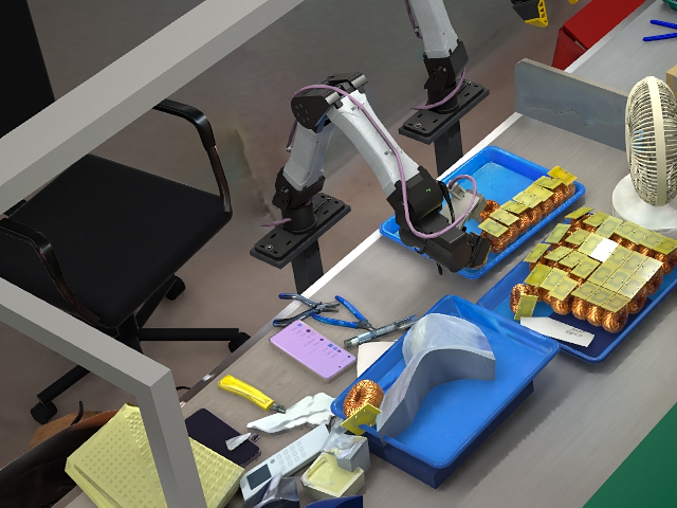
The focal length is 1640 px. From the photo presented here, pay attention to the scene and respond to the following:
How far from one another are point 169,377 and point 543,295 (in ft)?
4.39

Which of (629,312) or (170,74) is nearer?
(170,74)

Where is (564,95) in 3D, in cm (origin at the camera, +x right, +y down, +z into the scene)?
(45.1, -31.6, 327.0)

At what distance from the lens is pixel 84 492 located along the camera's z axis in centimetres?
271.4

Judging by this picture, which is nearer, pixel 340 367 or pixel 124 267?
pixel 340 367

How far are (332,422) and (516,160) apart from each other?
76.6 cm

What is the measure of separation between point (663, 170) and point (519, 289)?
325mm

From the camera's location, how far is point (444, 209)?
291.8cm

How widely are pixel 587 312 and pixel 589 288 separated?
0.05m

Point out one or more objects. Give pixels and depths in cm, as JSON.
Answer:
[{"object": "crumpled white tissue", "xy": [294, 419], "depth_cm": 277.0}, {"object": "blue tray", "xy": [483, 399], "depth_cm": 270.0}, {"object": "curved grey sheet", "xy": [472, 357], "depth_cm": 270.3}, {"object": "coil", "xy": [641, 233], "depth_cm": 295.4}]

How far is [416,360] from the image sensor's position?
8.774 ft

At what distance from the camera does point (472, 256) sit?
291.8 centimetres

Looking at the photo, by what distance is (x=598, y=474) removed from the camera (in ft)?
8.53

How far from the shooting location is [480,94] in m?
3.45

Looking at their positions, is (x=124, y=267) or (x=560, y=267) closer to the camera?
(x=560, y=267)

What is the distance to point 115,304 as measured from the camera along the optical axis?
3.50m

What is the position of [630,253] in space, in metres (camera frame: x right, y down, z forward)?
(0.519, -0.001, 2.908)

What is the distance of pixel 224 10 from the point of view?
2.27m
